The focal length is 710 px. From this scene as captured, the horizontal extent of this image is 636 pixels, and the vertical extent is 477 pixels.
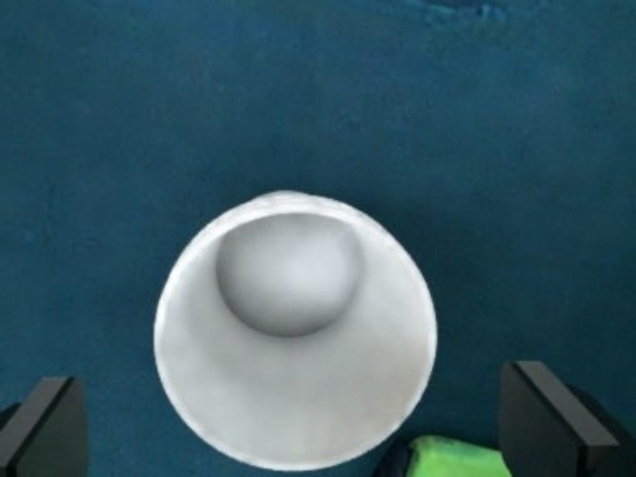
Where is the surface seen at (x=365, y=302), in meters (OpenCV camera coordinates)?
(0.016, 0.022, 0.248)

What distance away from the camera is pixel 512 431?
0.463ft

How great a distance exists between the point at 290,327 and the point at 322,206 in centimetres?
9.5

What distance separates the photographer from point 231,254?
0.835ft

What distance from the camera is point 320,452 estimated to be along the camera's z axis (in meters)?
0.194

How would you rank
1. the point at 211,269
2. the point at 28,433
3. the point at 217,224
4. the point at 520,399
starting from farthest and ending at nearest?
the point at 211,269 → the point at 217,224 → the point at 520,399 → the point at 28,433

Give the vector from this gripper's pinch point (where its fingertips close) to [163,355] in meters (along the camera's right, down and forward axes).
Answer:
(-0.035, -0.004, 0.030)

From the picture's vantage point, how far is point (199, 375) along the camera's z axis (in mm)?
205

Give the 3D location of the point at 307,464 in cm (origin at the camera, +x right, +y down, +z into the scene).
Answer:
(-0.3, 6.1, 19.1)

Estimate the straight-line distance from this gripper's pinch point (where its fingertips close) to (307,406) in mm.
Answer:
67

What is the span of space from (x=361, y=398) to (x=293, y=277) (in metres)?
0.062

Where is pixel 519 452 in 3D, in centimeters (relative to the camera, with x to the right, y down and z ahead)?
(3.9, 4.1, 13.8)

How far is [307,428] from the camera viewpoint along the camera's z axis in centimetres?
20.6

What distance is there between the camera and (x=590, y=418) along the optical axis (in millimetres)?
119

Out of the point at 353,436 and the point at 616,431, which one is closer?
the point at 616,431

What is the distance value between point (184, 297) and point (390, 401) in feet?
0.213

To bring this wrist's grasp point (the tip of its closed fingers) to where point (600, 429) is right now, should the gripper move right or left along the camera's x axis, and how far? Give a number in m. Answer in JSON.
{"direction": "right", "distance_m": 0.050}

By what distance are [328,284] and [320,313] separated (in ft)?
0.038

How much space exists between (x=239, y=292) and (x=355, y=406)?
70 millimetres

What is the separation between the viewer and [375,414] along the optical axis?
19.9 cm

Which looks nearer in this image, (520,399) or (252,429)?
(520,399)

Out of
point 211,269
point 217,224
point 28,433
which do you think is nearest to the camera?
point 28,433

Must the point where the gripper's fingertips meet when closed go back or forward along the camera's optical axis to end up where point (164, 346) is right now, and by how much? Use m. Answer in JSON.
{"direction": "forward", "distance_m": 0.030}

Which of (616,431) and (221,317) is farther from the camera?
(221,317)

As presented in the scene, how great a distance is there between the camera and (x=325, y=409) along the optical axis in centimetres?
21.4

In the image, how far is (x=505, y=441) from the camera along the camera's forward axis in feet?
0.477
